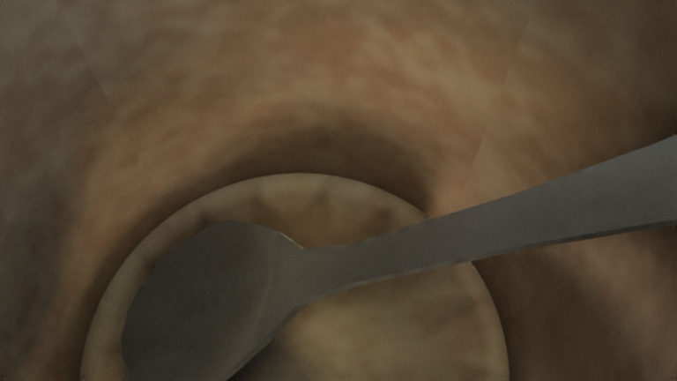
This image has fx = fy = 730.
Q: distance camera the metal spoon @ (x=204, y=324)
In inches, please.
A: 4.0 inches
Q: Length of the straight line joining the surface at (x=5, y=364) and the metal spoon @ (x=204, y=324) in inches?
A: 1.0 inches
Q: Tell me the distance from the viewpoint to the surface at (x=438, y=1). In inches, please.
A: 3.3 inches
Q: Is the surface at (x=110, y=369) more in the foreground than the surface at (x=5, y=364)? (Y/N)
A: N
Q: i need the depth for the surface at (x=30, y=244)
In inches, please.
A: 3.6 inches
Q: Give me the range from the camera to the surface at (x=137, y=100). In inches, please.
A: 3.8 inches
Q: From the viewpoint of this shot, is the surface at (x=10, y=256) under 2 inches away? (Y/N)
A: N
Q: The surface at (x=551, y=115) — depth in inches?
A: 3.2 inches
